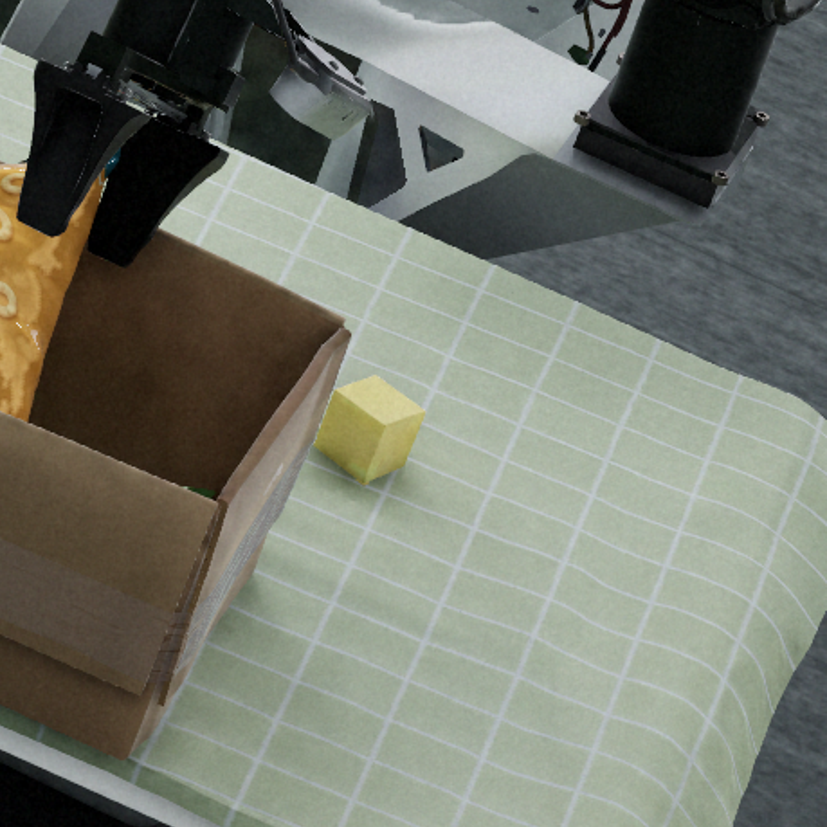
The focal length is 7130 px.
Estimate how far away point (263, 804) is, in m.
3.278
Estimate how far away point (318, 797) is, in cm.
329.6
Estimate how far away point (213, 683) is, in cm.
335.1
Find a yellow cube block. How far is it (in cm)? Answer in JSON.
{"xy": [373, 429], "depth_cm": 353.4}
